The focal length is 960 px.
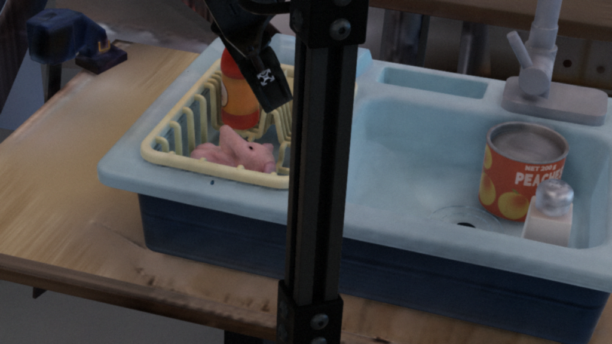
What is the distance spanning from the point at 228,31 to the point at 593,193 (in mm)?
331

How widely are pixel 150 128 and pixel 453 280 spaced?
26.3cm

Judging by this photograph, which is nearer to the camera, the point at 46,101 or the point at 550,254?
the point at 550,254

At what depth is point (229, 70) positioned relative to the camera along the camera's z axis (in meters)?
0.786

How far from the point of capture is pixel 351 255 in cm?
69.5

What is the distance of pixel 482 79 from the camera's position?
0.860m

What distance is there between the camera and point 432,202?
786 mm

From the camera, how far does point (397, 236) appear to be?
651 mm

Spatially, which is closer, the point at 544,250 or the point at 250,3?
the point at 250,3

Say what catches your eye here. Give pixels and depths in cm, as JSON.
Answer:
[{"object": "gray faucet knob", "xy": [535, 76], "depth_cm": 76.7}, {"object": "gray faucet spout", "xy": [546, 28], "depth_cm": 78.8}, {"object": "yellow dish rack", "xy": [274, 117], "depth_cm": 80.2}, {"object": "blue clamp", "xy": [52, 46], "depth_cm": 95.8}]

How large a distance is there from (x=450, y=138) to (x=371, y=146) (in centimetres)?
6.9

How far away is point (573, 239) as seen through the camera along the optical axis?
0.751 meters

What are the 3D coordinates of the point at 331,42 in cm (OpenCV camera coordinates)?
(1.0, -5.1, 37.5)

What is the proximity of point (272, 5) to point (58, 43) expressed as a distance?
60.4cm

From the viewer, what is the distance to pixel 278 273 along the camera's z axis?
728 mm

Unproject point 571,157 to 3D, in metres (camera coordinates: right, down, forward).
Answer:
(0.222, -0.012, 0.801)

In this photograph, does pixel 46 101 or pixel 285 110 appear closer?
pixel 285 110

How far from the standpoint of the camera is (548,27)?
78.8cm
